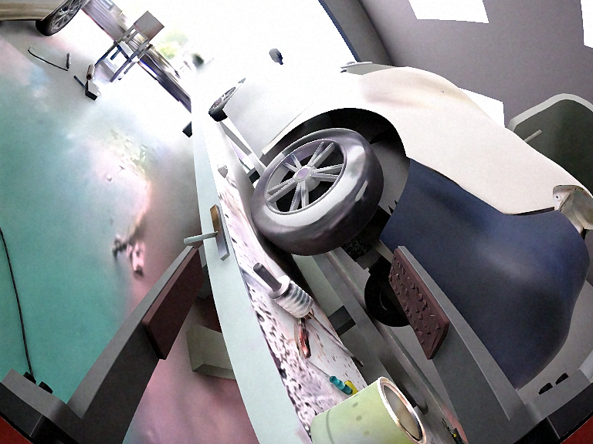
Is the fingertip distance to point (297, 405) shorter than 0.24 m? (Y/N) N
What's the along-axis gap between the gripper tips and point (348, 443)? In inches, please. Along the tool axis, point (348, 443) sits beyond the tool tip by 1.8 in.
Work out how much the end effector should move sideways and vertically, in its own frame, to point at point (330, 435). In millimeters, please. To line the gripper up with point (330, 435) in its own frame, it should move 58 mm to the right and 390 mm down.
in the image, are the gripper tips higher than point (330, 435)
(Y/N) Y.
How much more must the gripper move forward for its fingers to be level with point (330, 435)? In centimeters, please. Moving straight along its axis, the tool tip reaches the level of point (330, 435) after 6.9 cm.
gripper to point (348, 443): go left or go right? In the photo, point (348, 443) is found to the right of the gripper.
